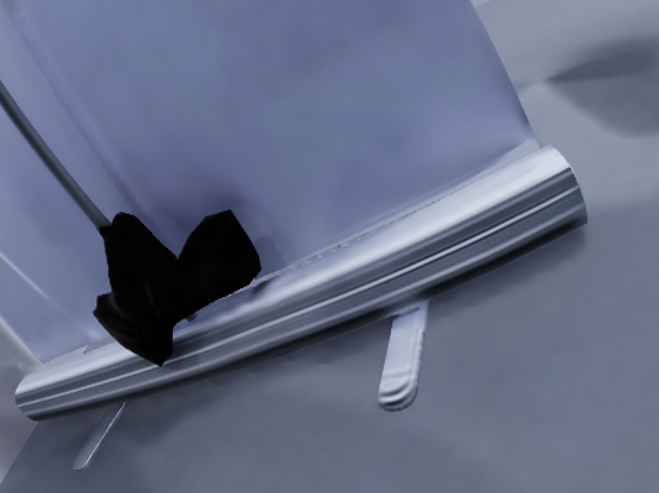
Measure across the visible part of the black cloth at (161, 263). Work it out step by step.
Real size: about 13.0 cm
Endpoints: (115, 213), (203, 307)
Size in pixels = sqrt((203 - 115)^2 + (307 - 213)^2) = 129 px
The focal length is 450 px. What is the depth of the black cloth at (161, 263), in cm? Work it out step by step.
Distance = focal length * real size / size in pixels = 450 * 13.0 / 129 = 45.3 cm
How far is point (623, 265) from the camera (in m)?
0.326
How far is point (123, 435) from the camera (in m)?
0.512
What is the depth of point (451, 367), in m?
0.357
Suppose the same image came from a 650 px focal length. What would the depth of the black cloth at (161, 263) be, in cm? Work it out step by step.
Distance = focal length * real size / size in pixels = 650 * 13.0 / 129 = 65.5 cm
